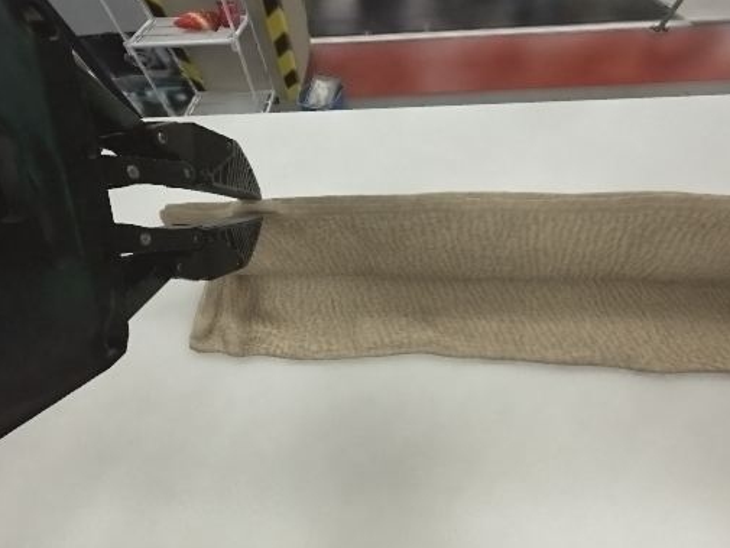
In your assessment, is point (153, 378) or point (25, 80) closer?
point (25, 80)

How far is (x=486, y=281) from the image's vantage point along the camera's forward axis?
25.6cm

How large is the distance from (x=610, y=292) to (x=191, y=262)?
1.089 ft

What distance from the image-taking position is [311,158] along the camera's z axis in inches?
13.91

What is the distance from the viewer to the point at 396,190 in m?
0.321

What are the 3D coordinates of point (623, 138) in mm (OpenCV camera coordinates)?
(341, -179, 347)

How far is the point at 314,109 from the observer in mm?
1653

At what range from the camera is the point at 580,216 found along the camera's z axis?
0.208 m

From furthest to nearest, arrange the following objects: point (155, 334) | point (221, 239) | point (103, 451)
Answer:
1. point (155, 334)
2. point (103, 451)
3. point (221, 239)

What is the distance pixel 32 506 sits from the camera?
0.629 feet

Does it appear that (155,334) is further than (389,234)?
Yes

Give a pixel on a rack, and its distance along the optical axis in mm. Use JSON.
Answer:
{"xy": [162, 38], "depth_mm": 1313}

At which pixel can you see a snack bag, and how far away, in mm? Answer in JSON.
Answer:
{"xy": [195, 22], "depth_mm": 1304}

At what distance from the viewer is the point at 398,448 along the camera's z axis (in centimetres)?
19.9

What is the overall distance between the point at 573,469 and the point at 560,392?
5.1 centimetres

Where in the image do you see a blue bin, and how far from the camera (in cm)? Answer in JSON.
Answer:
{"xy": [336, 103], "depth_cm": 169.3}

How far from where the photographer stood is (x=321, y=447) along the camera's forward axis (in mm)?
202

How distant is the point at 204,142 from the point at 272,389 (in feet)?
0.620

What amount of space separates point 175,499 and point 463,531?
8.06 inches

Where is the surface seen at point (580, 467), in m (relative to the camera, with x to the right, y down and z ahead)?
(0.156, 0.140, 0.190)
